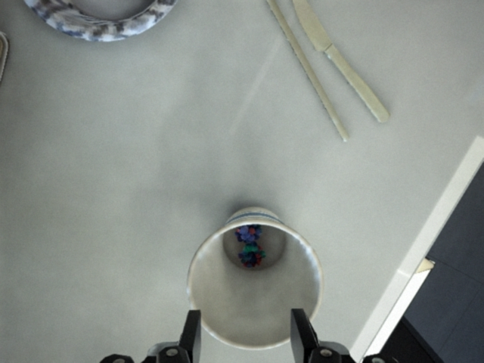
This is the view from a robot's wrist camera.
Query: how far are the fingertips from the chopstick located at (327, 102)? Roughly is fine.
Result: 0.22 meters.
Query: Estimate the distance from the fingertips to the beige knife located at (321, 42). Roughly is fine.
Result: 0.25 meters.
Query: Would you say the spot at (102, 6) is left or right of the gripper?
Result: Left.
